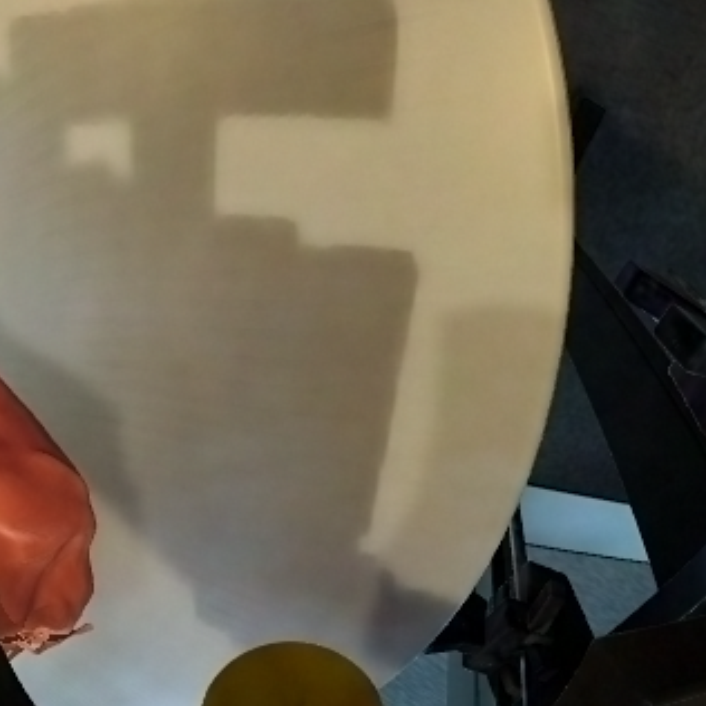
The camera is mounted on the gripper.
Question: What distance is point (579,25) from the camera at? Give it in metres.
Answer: 0.962 metres, roughly.

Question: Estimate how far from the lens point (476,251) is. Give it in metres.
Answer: Around 0.147 metres.

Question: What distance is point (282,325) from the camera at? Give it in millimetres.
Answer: I'd say 164 millimetres.

